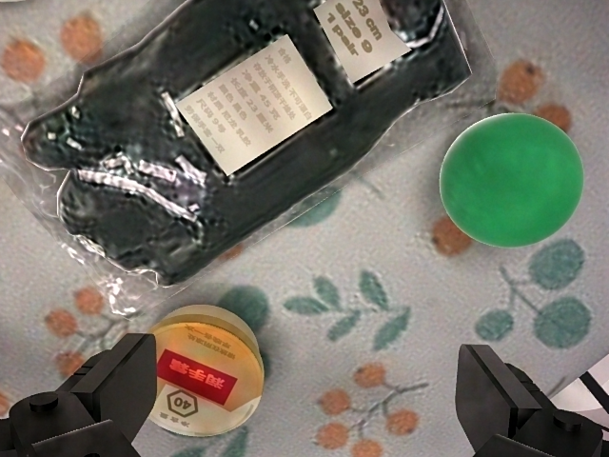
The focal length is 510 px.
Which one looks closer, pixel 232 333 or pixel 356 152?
pixel 356 152

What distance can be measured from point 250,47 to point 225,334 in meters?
0.143

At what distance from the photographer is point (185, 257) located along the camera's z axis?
10.28 inches

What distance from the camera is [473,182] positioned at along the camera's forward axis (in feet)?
0.705

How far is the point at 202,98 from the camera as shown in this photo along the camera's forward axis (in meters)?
0.231

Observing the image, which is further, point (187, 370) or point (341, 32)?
point (187, 370)

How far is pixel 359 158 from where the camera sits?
0.245m

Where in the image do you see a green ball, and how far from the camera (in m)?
(524, 165), 0.205 m

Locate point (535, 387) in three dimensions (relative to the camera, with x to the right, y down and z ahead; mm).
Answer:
(55, 38, 121)

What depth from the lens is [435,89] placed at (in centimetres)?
23.1

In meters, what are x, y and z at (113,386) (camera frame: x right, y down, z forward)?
(-0.043, 0.035, 0.113)

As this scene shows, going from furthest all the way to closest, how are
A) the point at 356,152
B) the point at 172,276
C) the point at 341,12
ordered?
the point at 172,276
the point at 356,152
the point at 341,12

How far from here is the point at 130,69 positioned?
23.1cm

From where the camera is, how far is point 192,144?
0.241 metres

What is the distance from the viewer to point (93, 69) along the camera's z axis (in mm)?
239

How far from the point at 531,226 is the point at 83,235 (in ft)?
0.702
